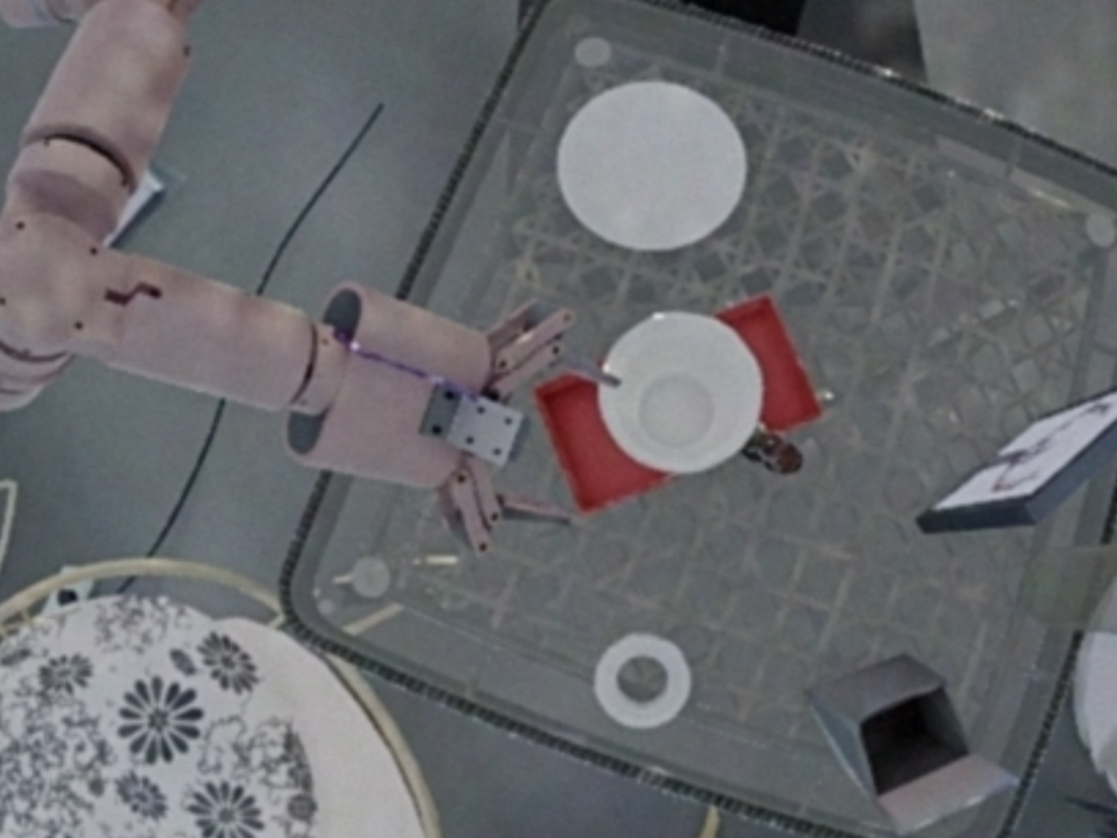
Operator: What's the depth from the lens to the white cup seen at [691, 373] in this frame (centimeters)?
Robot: 65.5 cm.
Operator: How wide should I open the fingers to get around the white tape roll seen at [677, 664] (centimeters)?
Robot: 6.7 cm.
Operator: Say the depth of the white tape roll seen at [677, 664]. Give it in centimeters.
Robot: 60.3 cm.
